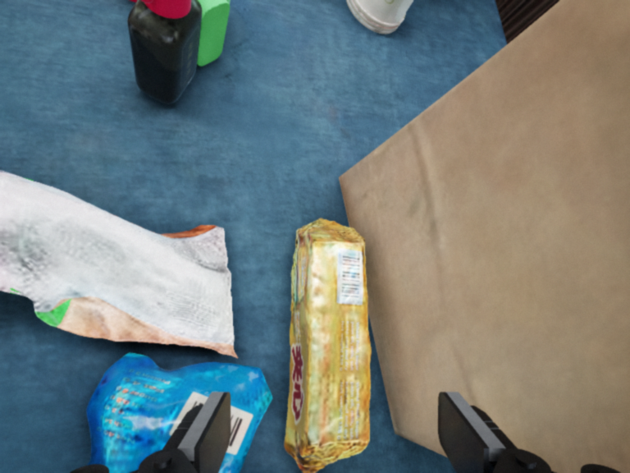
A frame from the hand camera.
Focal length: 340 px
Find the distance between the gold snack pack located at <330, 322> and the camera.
9.0 in
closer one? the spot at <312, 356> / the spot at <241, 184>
The spot at <312, 356>
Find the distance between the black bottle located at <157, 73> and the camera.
9.4 in
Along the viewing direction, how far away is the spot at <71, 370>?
8.2 in
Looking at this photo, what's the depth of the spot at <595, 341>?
5.4 in
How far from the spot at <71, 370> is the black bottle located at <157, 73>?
8.0 in
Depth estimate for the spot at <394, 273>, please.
10.0 in
